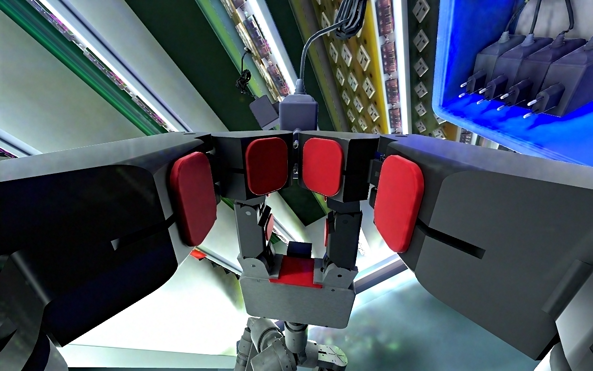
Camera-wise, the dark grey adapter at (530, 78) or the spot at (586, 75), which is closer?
the spot at (586, 75)
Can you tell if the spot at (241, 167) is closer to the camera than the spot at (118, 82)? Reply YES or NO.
YES
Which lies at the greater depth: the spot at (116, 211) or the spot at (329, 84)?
the spot at (329, 84)
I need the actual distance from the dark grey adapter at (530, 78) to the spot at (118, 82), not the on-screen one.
60.9 centimetres
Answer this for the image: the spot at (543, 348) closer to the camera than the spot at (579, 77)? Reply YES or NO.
YES
